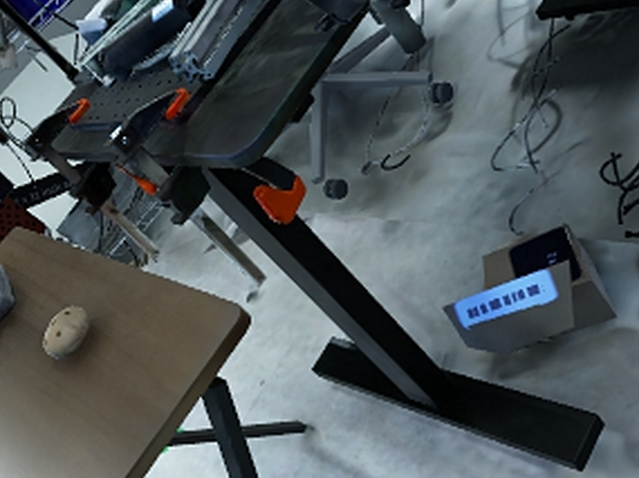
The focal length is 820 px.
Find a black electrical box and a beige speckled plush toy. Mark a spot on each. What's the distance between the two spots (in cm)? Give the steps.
Black electrical box: at (122, 63), depth ≈ 104.3 cm
Beige speckled plush toy: at (61, 335), depth ≈ 80.9 cm
Offset in the image plane ≈ 31.1 cm
Depth offset = 104.3 − 80.9 = 23.4 cm
Straight-line distance = √(offset in the image plane² + depth offset²) = √(31.1² + 23.4²) = 38.9 cm
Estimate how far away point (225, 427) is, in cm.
69.6
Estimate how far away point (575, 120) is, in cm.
170.3
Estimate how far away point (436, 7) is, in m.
2.421
